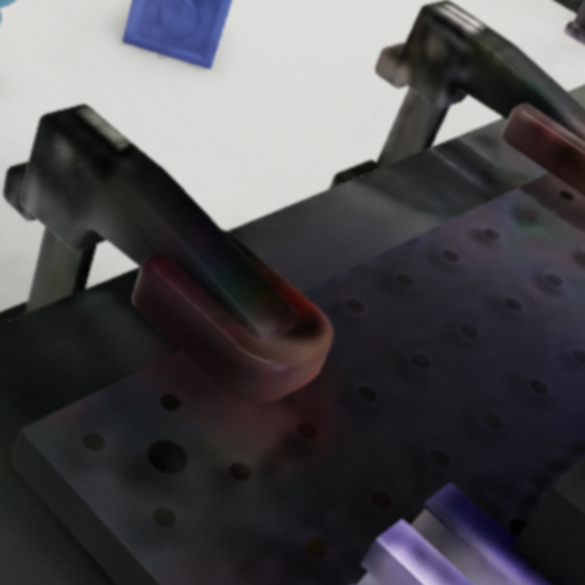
**How far does the blue cube seen at x=191, y=8 lie from the point of view of this shot (millimeters)? Reply in plain English.**
Depth: 640 mm.

**Of the spot at x=6, y=469 and the spot at x=534, y=309, which one is farther from the camera? Reply in plain English.**
The spot at x=534, y=309 is farther.

**Depth estimate for the spot at x=311, y=528, please. Give it in millimeters. Reply in plain English.**
Maybe 275 mm.

